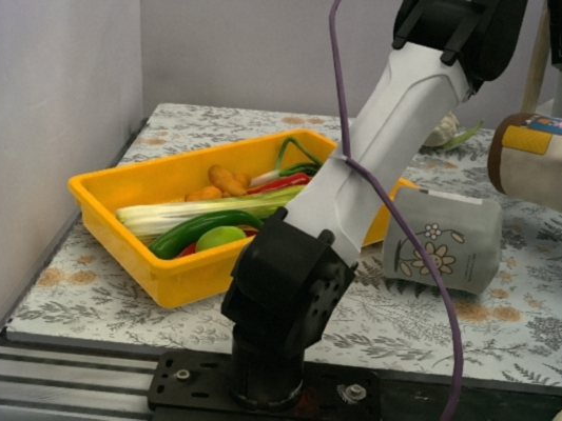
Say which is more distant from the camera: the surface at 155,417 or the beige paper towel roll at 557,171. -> beige paper towel roll at 557,171
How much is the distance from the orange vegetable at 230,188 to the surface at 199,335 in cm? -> 26.3
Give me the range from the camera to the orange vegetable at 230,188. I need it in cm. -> 95.7
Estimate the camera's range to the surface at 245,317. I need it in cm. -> 62.2
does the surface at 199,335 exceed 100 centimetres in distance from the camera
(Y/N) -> N.
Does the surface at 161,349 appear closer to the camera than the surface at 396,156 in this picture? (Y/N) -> N.
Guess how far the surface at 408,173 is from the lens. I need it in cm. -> 113.5
